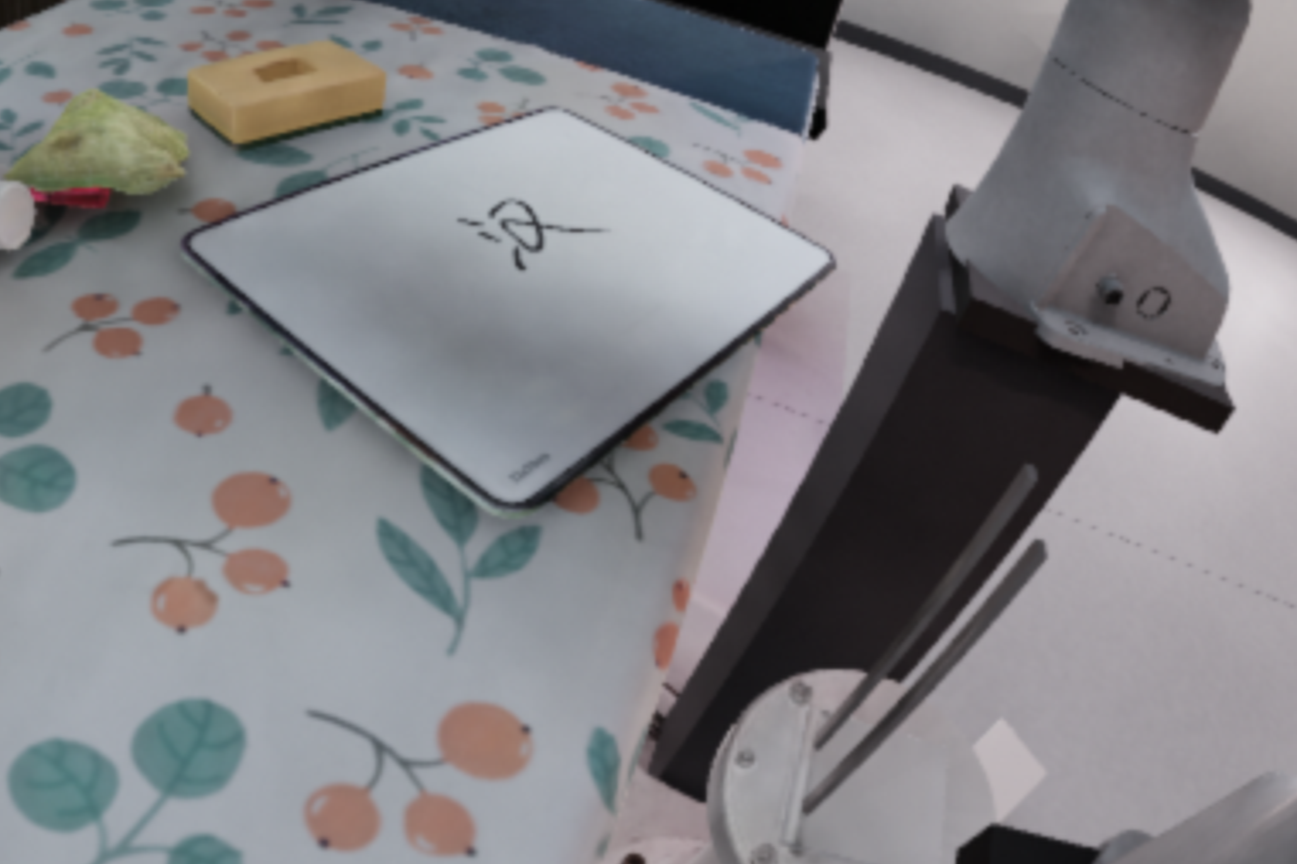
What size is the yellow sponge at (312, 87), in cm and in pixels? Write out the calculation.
True size ≈ 12.5 cm
Opposite edges: (191, 115), (385, 71)
Size in the image = √((385 − 191)² + (115 − 71)²) = 199 px
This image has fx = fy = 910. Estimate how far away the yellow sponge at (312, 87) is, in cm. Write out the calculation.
Depth = focal length × true size / size in the image = 910 × 12.5 / 199 = 57.2 cm
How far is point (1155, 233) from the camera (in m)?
0.442
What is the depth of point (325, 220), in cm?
46.0
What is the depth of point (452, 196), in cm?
50.0
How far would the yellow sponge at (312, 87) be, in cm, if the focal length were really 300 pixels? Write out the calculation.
Depth = focal length × true size / size in the image = 300 × 12.5 / 199 = 18.8 cm
